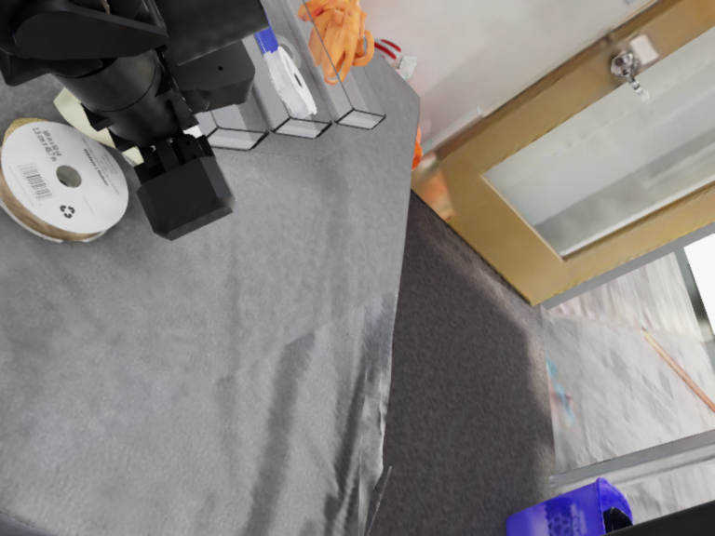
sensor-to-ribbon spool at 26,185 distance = 466 millimetres
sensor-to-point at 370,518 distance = 1599 millimetres
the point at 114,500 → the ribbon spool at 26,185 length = 236 millimetres
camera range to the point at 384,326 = 753 millimetres
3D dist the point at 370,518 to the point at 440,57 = 1626 millimetres
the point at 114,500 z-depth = 431 millimetres
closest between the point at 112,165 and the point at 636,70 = the point at 112,165
